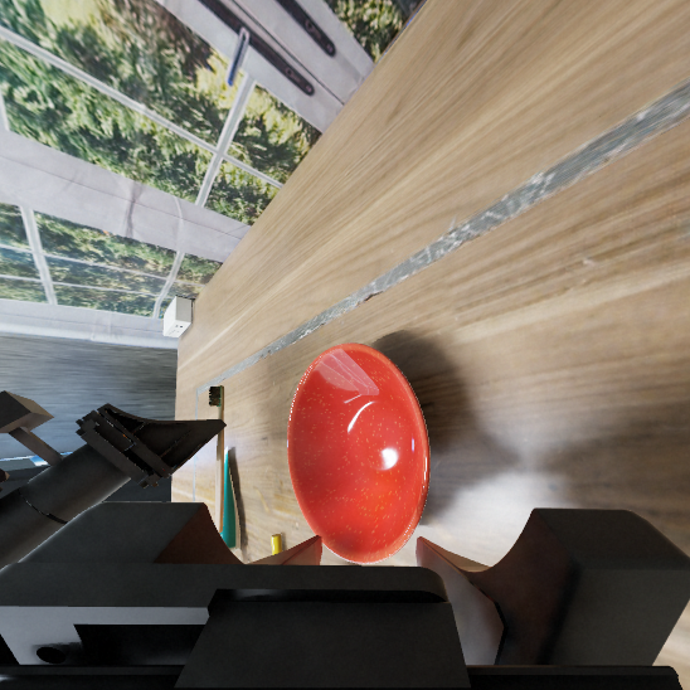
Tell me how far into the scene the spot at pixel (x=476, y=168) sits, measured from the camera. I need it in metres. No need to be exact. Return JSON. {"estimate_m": 0.21}
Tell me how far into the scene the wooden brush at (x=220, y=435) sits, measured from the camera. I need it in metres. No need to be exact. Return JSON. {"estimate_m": 0.36}
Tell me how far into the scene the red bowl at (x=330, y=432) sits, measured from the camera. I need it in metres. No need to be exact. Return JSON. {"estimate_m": 0.27}
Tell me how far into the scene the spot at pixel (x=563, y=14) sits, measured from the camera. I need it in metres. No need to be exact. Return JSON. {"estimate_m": 0.18}
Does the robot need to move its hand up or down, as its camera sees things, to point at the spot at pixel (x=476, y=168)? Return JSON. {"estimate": "up"}
